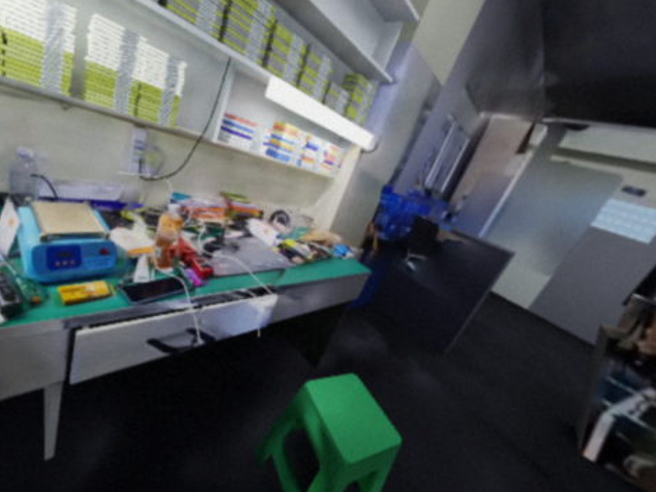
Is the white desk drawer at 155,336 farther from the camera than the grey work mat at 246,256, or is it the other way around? the grey work mat
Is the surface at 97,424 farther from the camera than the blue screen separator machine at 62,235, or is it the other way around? the surface at 97,424
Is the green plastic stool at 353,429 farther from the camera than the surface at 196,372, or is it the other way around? the surface at 196,372
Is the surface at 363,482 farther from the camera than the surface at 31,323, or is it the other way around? the surface at 363,482
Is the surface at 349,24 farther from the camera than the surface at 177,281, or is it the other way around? the surface at 349,24
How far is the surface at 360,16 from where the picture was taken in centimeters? 128.0 centimeters
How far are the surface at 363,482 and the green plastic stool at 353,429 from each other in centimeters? 37.5 centimeters
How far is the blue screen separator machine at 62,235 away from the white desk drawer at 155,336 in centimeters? 34.1 centimeters
